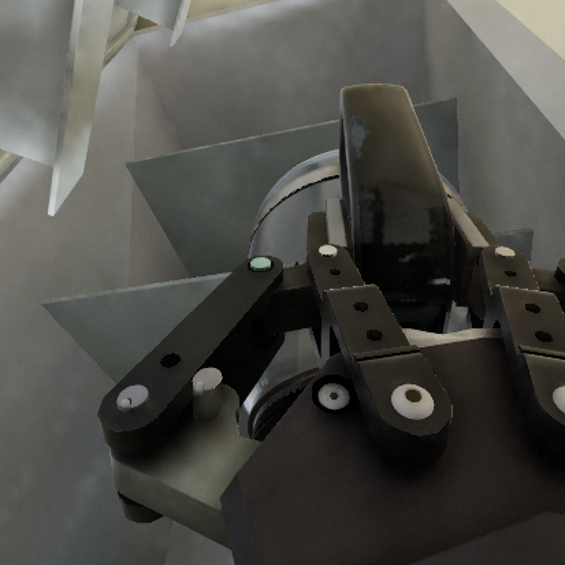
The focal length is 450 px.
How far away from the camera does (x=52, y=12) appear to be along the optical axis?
244mm

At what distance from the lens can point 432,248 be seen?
0.131 metres

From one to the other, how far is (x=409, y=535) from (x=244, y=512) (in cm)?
2.3

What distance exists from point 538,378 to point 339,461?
1.39 inches

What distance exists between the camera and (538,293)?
98mm

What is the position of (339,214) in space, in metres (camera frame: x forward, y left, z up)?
(0.147, -0.020, 0.025)

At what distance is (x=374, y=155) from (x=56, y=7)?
0.719 ft

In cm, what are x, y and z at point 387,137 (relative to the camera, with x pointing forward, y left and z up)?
(15.6, -4.0, 5.6)

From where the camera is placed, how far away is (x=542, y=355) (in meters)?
0.081

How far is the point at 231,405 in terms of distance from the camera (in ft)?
0.316

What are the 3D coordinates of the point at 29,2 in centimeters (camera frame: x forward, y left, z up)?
(24.0, 14.4, 16.4)

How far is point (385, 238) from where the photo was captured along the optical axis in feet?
0.433

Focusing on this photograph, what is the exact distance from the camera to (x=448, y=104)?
0.454m

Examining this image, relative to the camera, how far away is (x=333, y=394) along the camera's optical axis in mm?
85

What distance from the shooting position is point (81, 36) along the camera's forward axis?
21.4 centimetres
